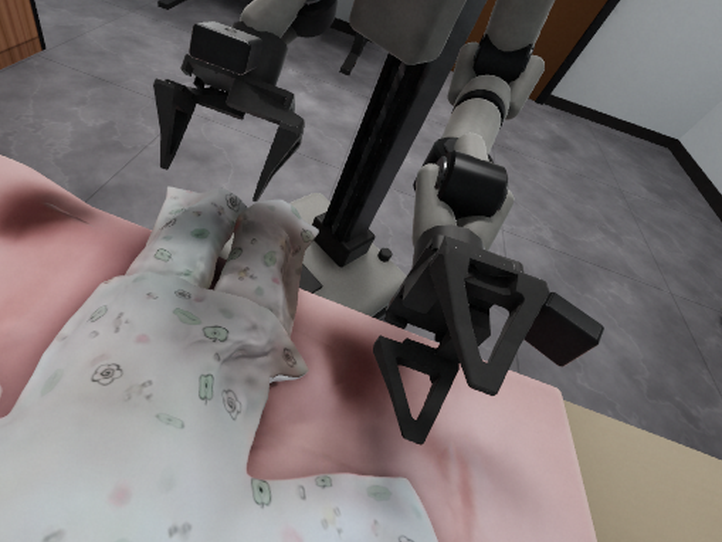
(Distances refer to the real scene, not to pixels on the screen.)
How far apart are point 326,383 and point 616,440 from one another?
0.301 meters

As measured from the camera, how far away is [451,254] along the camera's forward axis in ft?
0.817

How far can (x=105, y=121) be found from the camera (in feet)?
4.858

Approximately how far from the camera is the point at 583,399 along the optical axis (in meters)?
1.497

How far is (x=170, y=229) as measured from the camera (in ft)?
1.240

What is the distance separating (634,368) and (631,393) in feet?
0.415

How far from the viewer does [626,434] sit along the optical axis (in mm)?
474

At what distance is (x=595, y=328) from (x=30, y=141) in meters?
1.822

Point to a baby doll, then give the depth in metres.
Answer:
(118,460), 0.218 metres

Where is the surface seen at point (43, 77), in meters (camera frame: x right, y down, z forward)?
(-1.473, -0.894, 1.506)

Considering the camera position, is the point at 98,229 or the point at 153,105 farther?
the point at 153,105

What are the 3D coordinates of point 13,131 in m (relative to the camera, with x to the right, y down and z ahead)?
(-1.366, -0.545, 1.282)

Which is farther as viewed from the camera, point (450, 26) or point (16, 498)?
point (450, 26)

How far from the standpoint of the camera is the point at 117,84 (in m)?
1.647

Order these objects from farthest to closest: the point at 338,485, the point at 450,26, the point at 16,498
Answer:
the point at 450,26
the point at 338,485
the point at 16,498

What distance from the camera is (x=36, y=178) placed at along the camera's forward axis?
0.398 metres

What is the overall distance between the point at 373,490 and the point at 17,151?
1.698m

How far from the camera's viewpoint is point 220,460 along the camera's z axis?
27.0 centimetres
